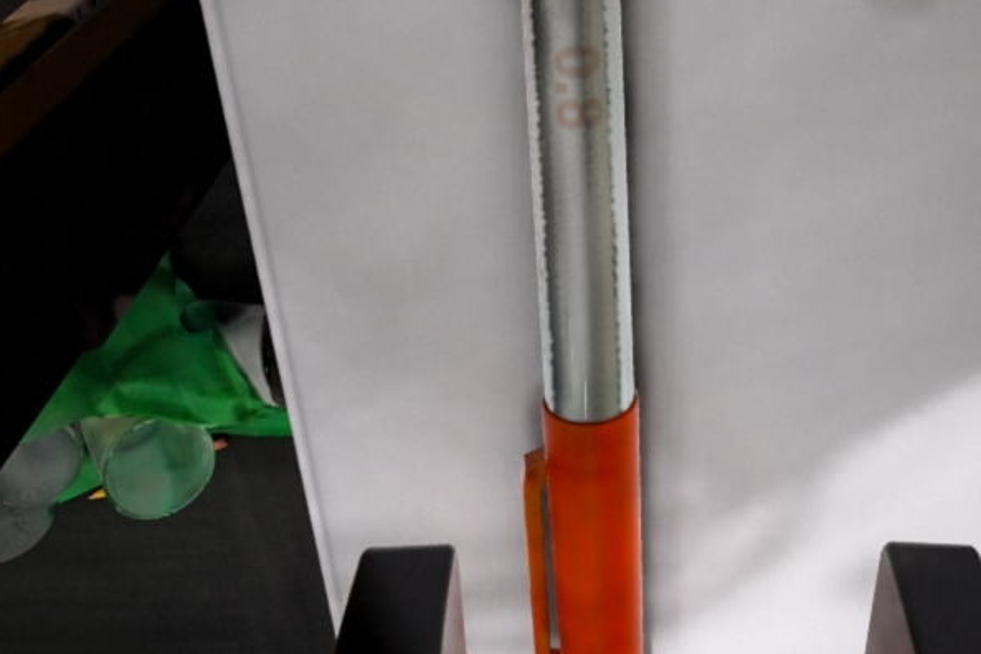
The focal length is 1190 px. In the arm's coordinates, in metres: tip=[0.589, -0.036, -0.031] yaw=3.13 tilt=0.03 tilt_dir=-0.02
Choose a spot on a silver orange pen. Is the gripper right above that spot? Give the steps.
Silver orange pen: pixel (587, 215)
Where the gripper would land: (661, 256)
Error right in the image ≈ -0.008 m
Error up in the image ≈ 0.012 m
Image right, in the arm's axes = (cos(yaw), sin(yaw)) = (cos(3.13), sin(3.13)) = (-1.000, 0.012)
Image up, in the arm's axes = (-sin(yaw), cos(yaw)) = (-0.012, -1.000)
Move = error right × image right + error up × image up = -0.008 × (-1.000, 0.012) + 0.012 × (-0.012, -1.000) = (0.008, -0.012) m
New position = tip + move = (0.589, -0.036) + (0.008, -0.012) = (0.597, -0.048) m
Distance to move = √(0.008² + (-0.012)²) = 0.014 m
Lined up (within 0.02 m)? 0.014 < 0.02, so yes
